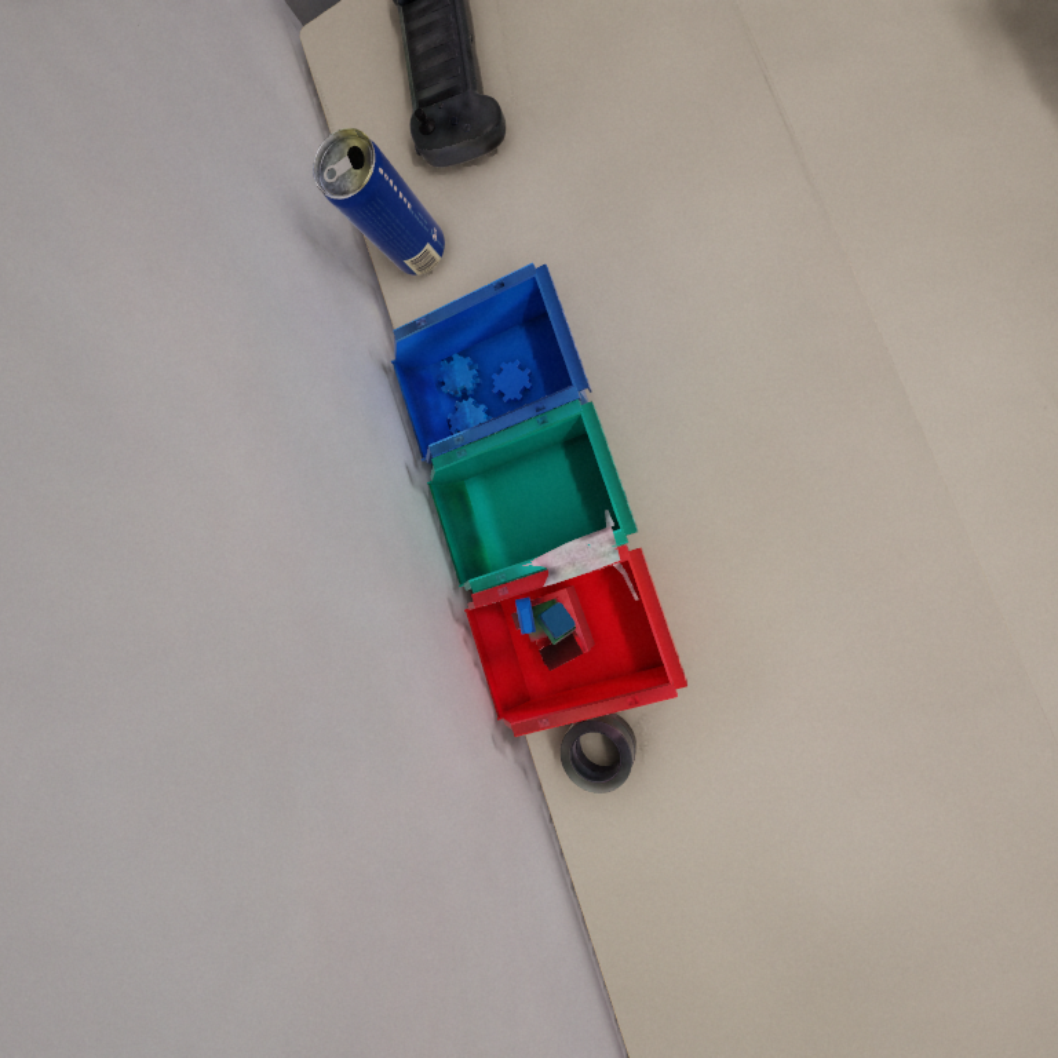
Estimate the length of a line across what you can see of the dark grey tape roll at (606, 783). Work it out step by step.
True size ≈ 6.2 cm
Opposite edges: (561, 754), (633, 754)
Apparent size = 633 - 561 = 72 px
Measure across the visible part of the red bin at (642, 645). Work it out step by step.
True size ≈ 13.6 cm
Opposite edges: (544, 555), (597, 716)
Apparent size = √((597 - 544)² + (716 - 555)²) = 169 px
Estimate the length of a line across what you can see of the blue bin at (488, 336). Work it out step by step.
True size ≈ 12.4 cm
Opposite edges: (459, 297), (509, 426)
Apparent size = √((509 - 459)² + (426 - 297)²) = 138 px
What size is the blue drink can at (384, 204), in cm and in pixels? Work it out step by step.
True size ≈ 14.3 cm
Opposite edges: (322, 142), (440, 260)
Apparent size = √((440 - 322)² + (260 - 142)²) = 167 px
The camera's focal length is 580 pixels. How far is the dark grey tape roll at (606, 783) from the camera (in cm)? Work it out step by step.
Depth = focal length × true size / apparent size = 580 × 6.2 / 72 = 49.9 cm
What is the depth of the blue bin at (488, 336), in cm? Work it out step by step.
Depth = focal length × true size / apparent size = 580 × 12.4 / 138 = 52.1 cm
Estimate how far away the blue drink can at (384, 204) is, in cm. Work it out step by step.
Depth = focal length × true size / apparent size = 580 × 14.3 / 167 = 49.7 cm
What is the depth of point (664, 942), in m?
0.518
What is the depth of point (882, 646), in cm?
47.5
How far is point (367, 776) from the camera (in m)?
0.329
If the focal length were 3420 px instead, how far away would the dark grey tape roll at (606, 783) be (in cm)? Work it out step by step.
Depth = focal length × true size / apparent size = 3420 × 6.2 / 72 = 294.5 cm
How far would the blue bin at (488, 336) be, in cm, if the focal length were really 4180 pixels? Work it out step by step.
Depth = focal length × true size / apparent size = 4180 × 12.4 / 138 = 375.6 cm
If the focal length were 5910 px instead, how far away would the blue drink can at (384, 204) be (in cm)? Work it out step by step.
Depth = focal length × true size / apparent size = 5910 × 14.3 / 167 = 506.1 cm
